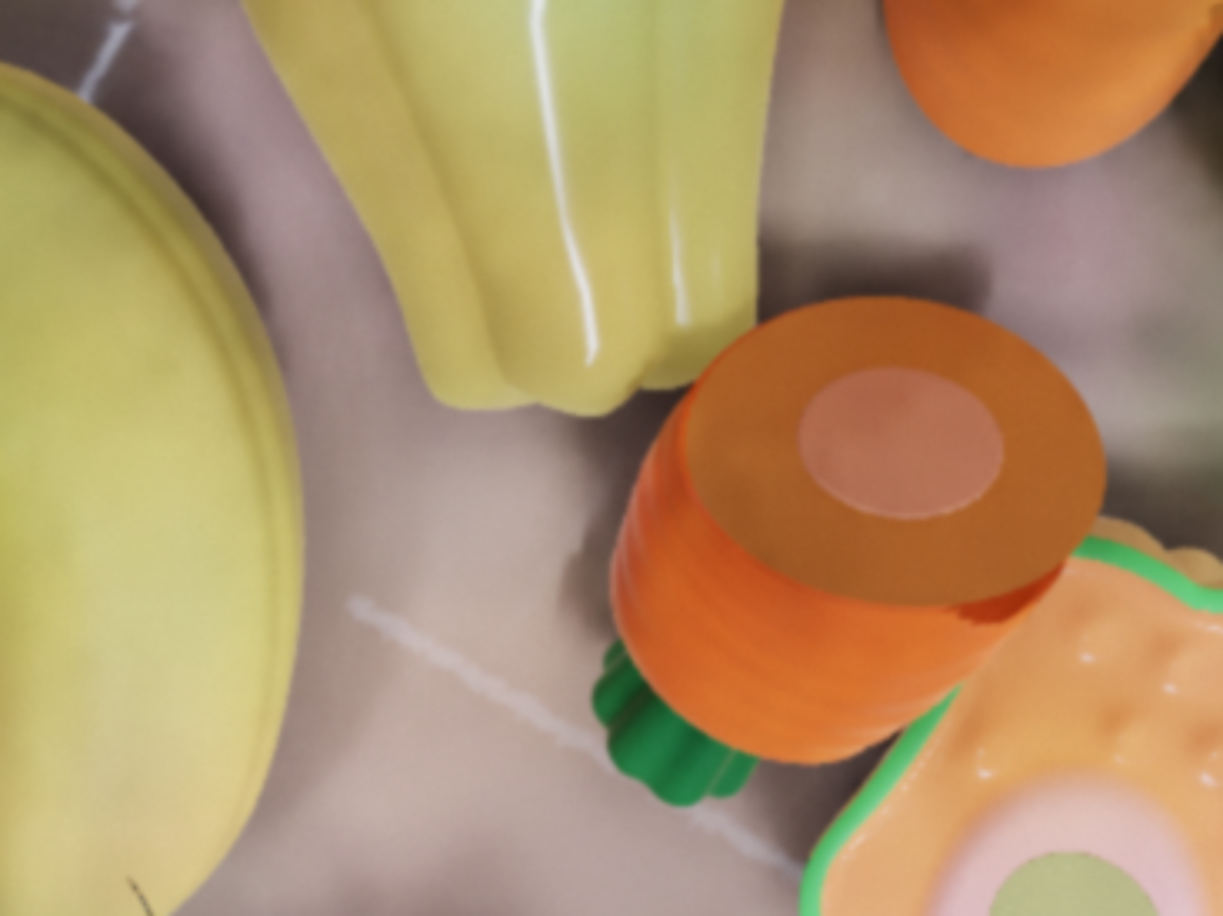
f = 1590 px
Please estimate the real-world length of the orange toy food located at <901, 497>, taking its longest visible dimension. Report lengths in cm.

About 5.4 cm.

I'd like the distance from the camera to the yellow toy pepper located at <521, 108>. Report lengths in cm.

About 12.9 cm.

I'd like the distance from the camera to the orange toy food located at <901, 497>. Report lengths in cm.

About 13.3 cm.

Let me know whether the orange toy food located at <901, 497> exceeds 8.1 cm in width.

No.

